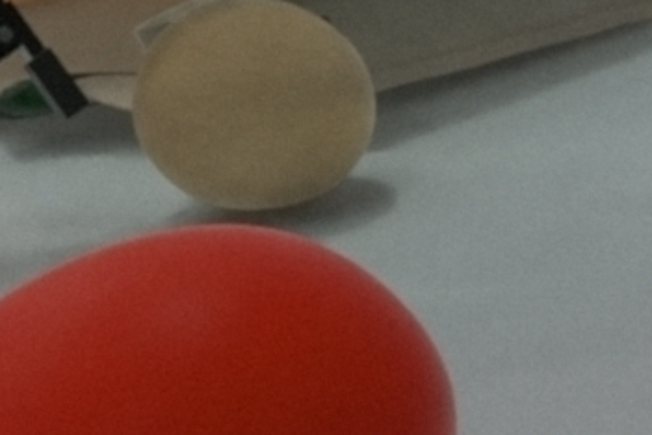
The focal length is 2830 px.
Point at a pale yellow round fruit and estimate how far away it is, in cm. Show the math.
Location: (233, 90)
Opposite edges: (132, 103), (374, 103)
Apparent size = 374 - 132 = 242 px
Actual size ≈ 5.7 cm
Distance from the camera = focal length × actual size / apparent size = 2830 × 5.7 / 242 = 66.7 cm
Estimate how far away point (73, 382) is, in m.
0.364
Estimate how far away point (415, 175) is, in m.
0.693
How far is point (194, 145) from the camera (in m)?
0.655
